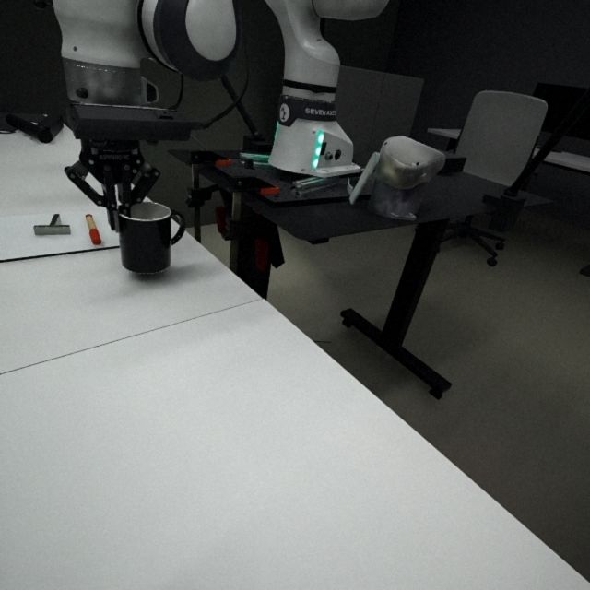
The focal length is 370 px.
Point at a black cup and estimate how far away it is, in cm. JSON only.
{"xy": [153, 228], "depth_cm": 58.1}
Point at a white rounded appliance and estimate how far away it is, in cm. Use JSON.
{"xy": [395, 173], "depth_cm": 70.0}
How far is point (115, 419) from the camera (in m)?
0.40
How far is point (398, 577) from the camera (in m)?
0.31
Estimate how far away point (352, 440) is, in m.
0.42
